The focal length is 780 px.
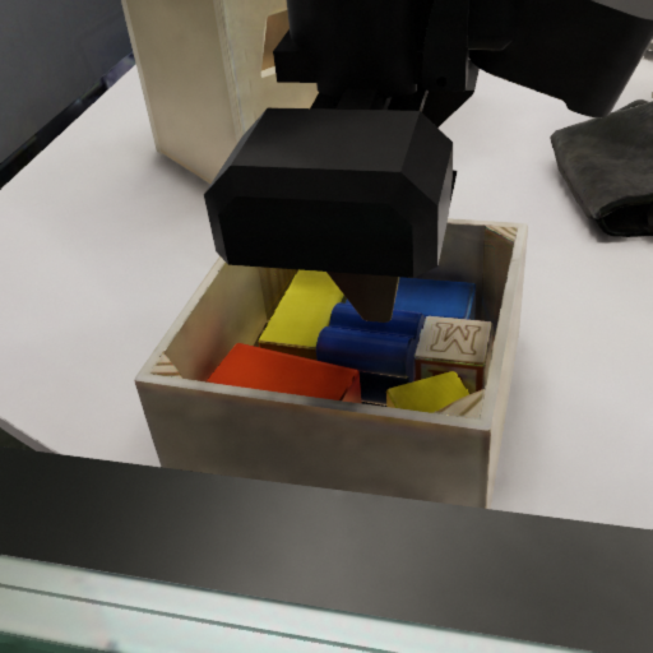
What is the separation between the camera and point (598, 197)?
44.4 cm

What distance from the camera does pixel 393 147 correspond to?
0.649ft

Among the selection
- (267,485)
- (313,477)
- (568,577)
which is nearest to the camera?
(568,577)

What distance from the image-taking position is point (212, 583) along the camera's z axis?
17.5 centimetres

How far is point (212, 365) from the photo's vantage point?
1.130 ft

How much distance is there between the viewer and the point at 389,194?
18.8 cm

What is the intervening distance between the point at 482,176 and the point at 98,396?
0.288 m

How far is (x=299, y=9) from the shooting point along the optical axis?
0.775 feet

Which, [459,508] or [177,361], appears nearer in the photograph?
[459,508]

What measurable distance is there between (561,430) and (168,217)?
11.53 inches

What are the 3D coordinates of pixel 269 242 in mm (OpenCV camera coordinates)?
(-15, -22, 204)

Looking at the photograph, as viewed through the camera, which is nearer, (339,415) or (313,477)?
(339,415)

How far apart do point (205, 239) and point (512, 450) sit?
24.3cm

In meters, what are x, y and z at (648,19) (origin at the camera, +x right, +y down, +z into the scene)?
(0.088, -0.084, 0.214)

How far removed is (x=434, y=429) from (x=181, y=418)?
0.317 feet

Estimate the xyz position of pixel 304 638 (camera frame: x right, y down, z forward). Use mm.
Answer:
(-4, 49, 124)

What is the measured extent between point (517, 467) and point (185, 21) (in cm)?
32.3

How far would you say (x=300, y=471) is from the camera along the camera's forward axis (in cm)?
29.3

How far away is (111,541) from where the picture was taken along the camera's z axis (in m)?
0.186

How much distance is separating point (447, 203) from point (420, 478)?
108mm

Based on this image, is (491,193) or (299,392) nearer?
(299,392)

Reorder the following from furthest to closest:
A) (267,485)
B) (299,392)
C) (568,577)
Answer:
(299,392), (267,485), (568,577)

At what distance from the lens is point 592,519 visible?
296 mm
